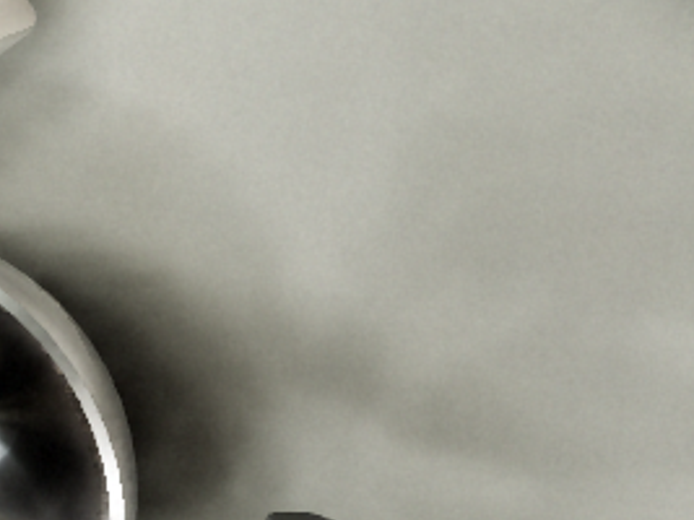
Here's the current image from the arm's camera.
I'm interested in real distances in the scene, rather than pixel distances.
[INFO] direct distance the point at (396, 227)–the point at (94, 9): 44 millimetres
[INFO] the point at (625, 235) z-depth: 195 millimetres
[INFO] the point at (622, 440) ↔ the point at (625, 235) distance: 24 millimetres
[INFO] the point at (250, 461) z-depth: 211 millimetres
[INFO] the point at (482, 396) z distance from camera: 203 millimetres
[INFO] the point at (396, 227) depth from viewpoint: 200 millimetres
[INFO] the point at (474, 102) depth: 195 millimetres
